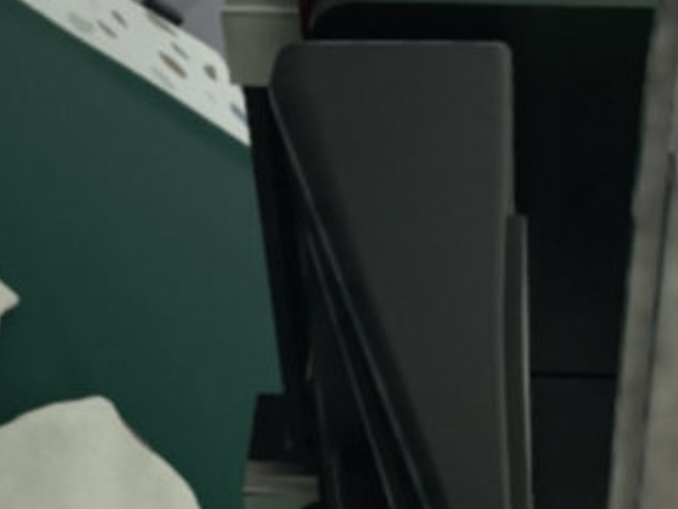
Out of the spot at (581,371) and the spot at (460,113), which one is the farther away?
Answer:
The spot at (581,371)
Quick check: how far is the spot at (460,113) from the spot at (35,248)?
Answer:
About 37.8 centimeters
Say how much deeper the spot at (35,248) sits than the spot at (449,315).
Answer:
About 37.8 centimeters
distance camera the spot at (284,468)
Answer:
About 20.7 centimeters
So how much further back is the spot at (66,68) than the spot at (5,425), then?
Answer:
About 22.2 centimeters
